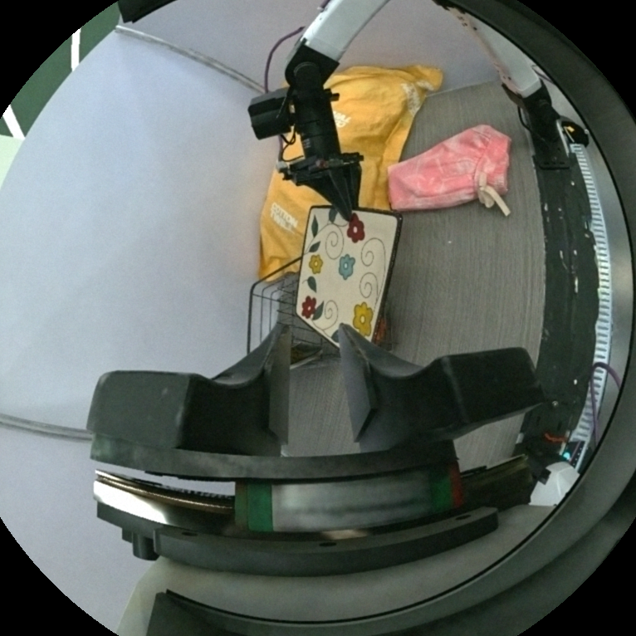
is the square plate seen at column 356, row 280 closer than 51 centimeters to the camera
[A] No [B] Yes

[B] Yes

When you look at this photo, can you tell me which of the two, point column 507, row 163 or point column 372, row 164, is positioned farther away from the camera that took it?
[A] point column 507, row 163 [B] point column 372, row 164

[B] point column 372, row 164

Does point column 444, row 225 lie farther from the camera than point column 307, row 591?
[A] Yes [B] No

[A] Yes

Which is closer to the camera if you compare point column 291, row 240 and point column 445, row 185?
[A] point column 291, row 240 [B] point column 445, row 185

[B] point column 445, row 185

Checking: how far is the pink cloth seen at column 419, row 181 from my camera right now?
[A] 104.1 centimeters [B] 70.3 centimeters [C] 47.4 centimeters [D] 32.0 centimeters

[C] 47.4 centimeters

